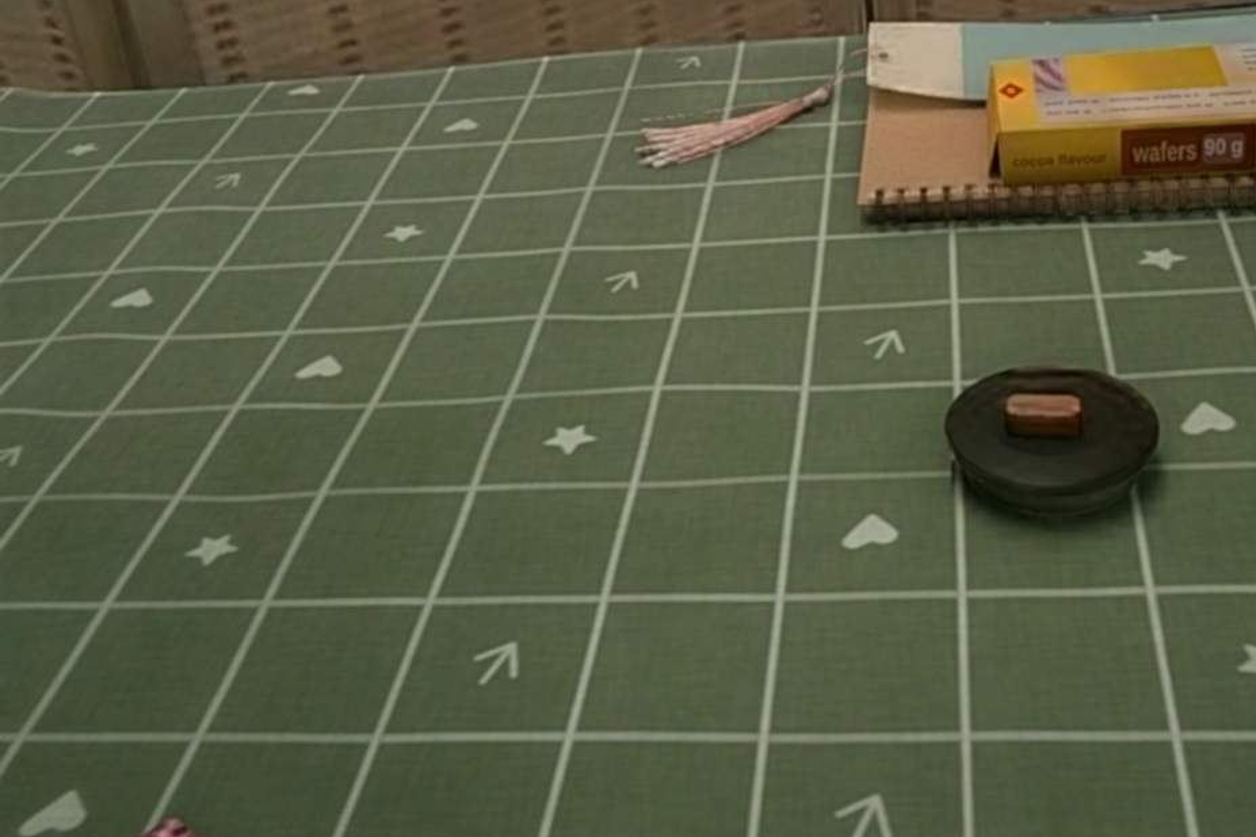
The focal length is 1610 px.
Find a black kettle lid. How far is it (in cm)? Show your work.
Location: (1018, 432)
Endpoints: (944, 440), (1159, 440)
Span in pixels = 1159 − 944 = 215 px
True span ≈ 5.8 cm
Depth = focal length × true span / span in pixels = 1610 × 5.8 / 215 = 43.4 cm
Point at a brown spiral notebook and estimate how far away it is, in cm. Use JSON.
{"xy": [912, 140], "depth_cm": 63.6}
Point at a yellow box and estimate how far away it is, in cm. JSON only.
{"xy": [1053, 118], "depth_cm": 58.2}
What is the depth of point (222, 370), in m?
0.57
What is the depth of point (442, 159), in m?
0.70
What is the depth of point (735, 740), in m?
0.38
